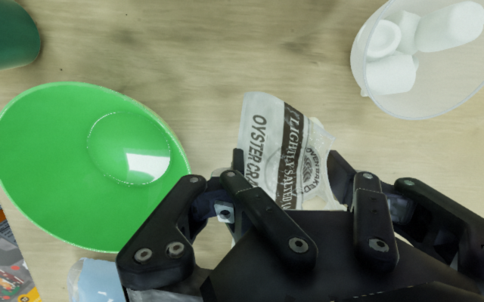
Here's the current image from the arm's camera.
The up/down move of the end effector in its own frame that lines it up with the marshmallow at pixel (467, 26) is 8.8 cm up.
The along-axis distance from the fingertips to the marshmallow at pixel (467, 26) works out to 1.8 cm.
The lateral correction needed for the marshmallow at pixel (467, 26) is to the right.
